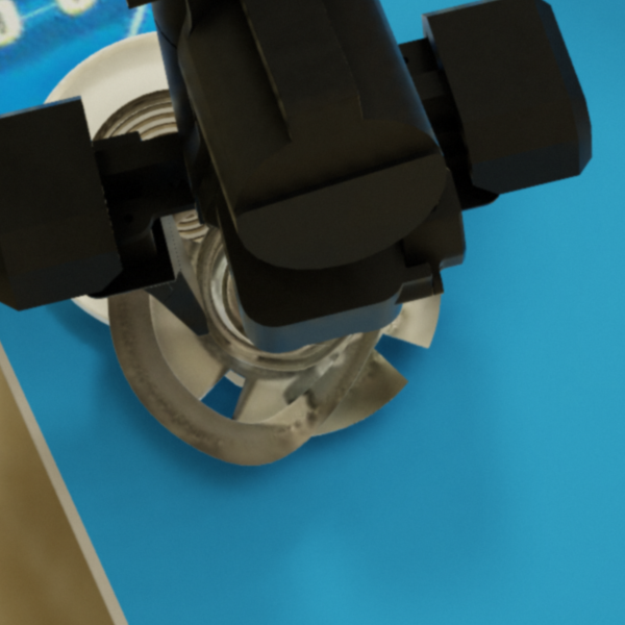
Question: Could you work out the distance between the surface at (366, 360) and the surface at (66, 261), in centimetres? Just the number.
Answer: 14

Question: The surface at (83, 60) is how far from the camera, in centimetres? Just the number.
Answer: 100

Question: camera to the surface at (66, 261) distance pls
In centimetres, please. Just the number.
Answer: 86

